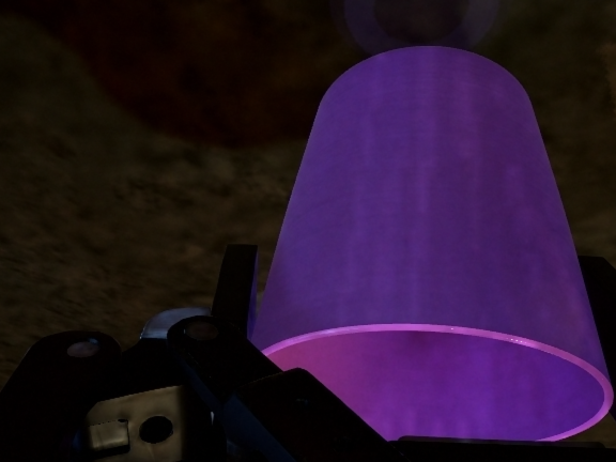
(1) nearer the camera? pixel 175,459 or pixel 609,99
Solution: pixel 175,459
(2) Estimate the real-world distance between pixel 510,188 and pixel 609,99.
Solution: 9.3 cm
(3) What's the straight distance from pixel 605,26 over to pixel 398,108?
Solution: 7.6 cm
